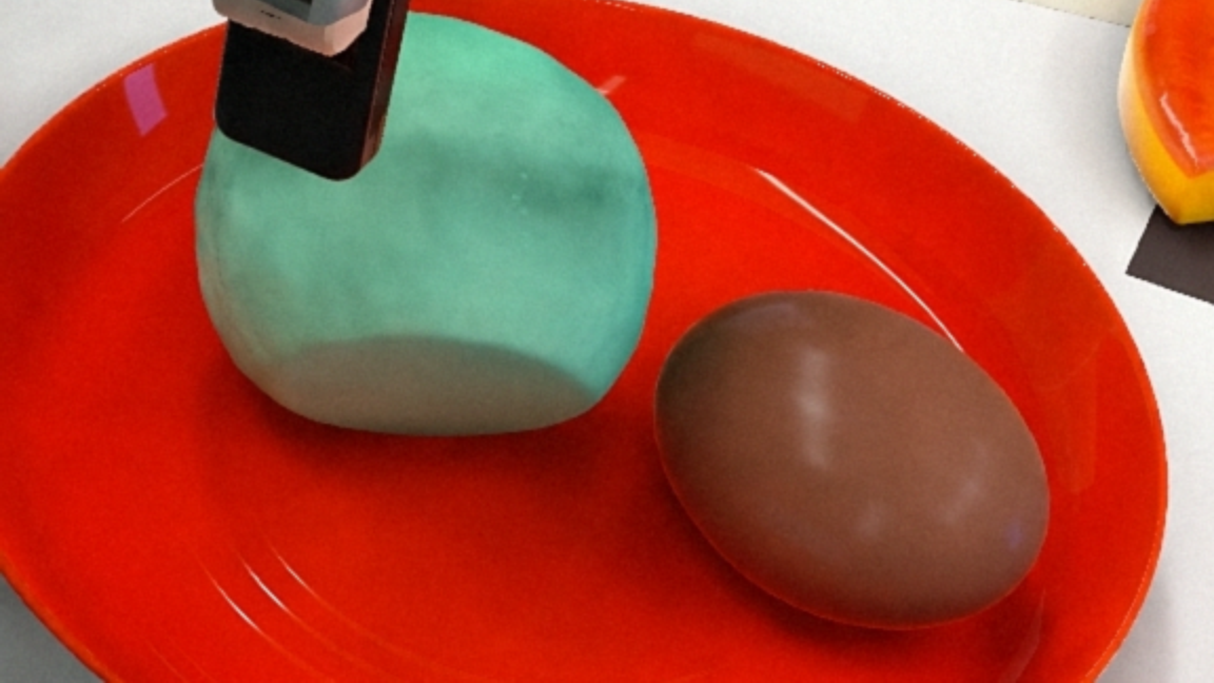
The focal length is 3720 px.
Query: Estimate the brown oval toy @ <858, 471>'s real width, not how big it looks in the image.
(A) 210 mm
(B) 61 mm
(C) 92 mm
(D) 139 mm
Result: B
